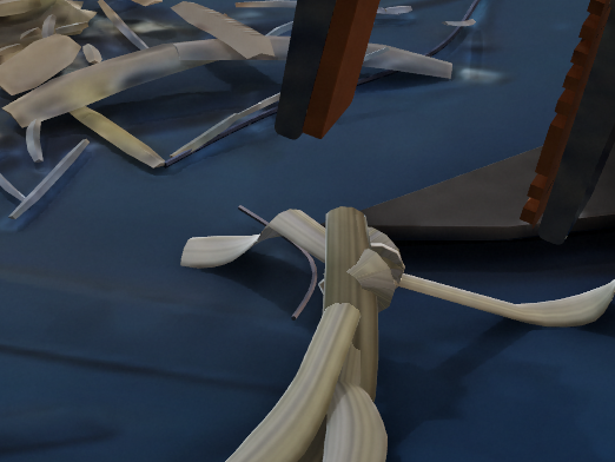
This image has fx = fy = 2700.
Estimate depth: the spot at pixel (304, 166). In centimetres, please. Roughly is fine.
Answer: approximately 50 cm
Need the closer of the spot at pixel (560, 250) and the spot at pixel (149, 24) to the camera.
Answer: the spot at pixel (560, 250)
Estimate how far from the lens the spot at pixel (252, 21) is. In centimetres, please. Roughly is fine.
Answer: approximately 57 cm
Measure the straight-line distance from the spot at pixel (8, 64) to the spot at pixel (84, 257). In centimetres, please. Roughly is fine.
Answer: approximately 8 cm
